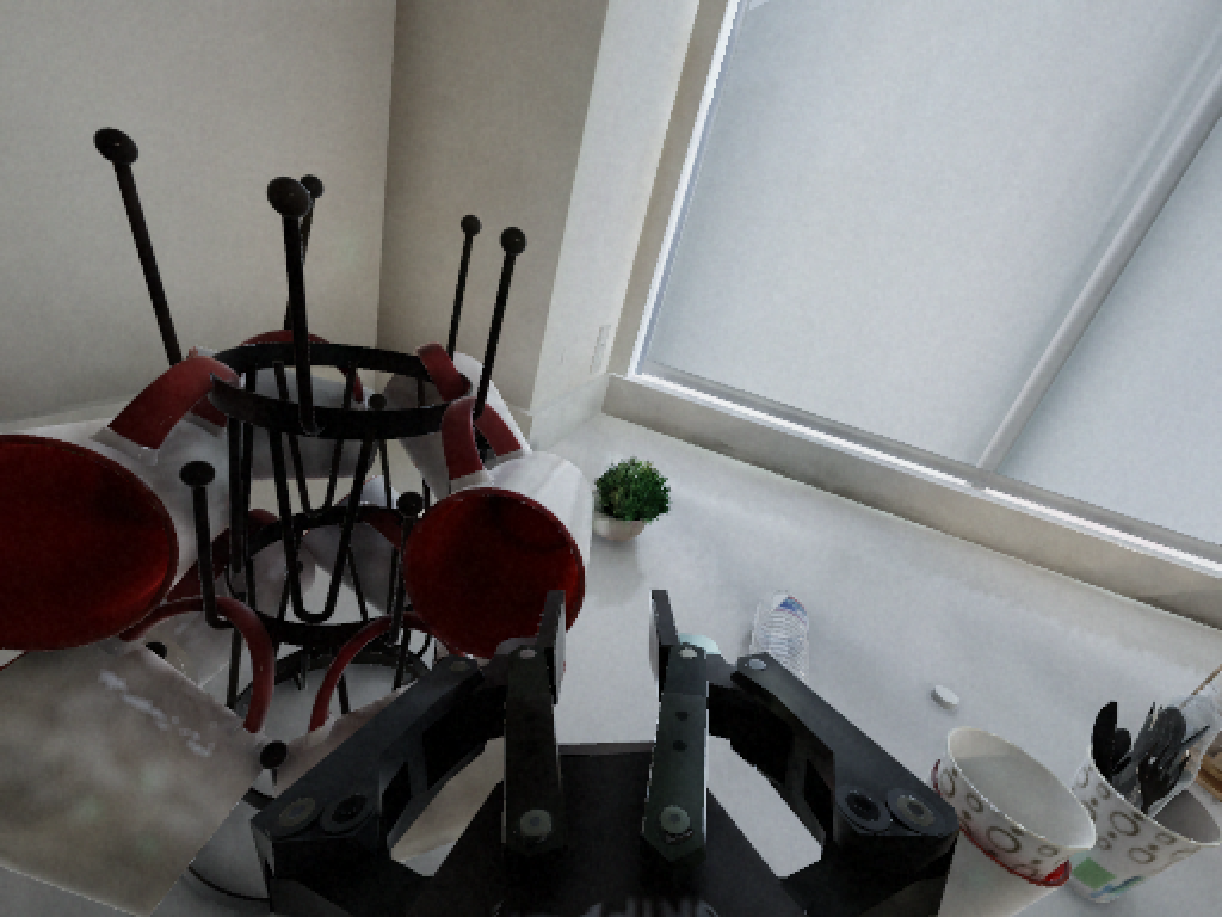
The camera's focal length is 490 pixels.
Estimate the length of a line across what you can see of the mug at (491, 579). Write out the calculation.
Real size ~ 12.1 cm
Opposite edges: (470, 654), (529, 451)
Size in the image = sqrt((529 - 470)**2 + (654 - 451)**2) = 211 px
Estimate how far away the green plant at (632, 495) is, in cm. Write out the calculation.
Real size ~ 12.7 cm
Opposite edges: (632, 456), (632, 539)
Size in the image = 539 - 456 = 83 px
Depth = focal length * real size / size in the image = 490 * 12.7 / 83 = 75.0 cm
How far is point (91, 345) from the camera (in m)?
0.546
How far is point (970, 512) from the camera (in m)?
1.121
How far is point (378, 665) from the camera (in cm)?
47.3
